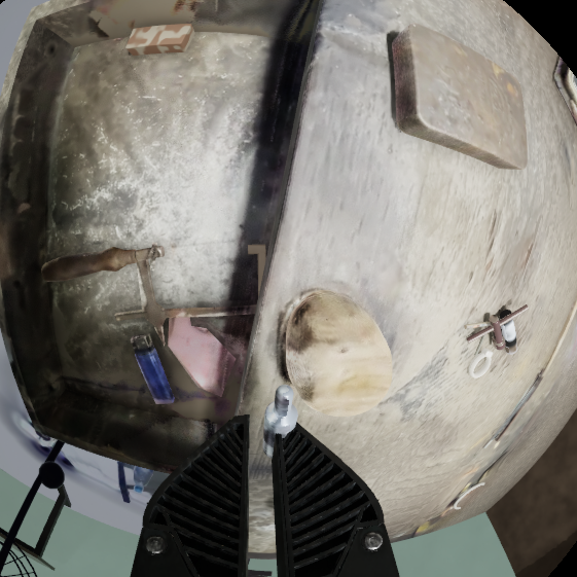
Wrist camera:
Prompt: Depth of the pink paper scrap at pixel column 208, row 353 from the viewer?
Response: About 26.4 cm from the camera.

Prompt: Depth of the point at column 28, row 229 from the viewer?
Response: About 17.3 cm from the camera.

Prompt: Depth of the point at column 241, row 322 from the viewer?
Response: About 25.9 cm from the camera.

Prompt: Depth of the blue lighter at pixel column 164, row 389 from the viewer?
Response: About 26.2 cm from the camera.

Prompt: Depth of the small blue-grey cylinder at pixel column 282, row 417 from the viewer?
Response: About 7.1 cm from the camera.

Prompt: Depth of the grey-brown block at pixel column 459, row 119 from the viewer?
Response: About 9.8 cm from the camera.

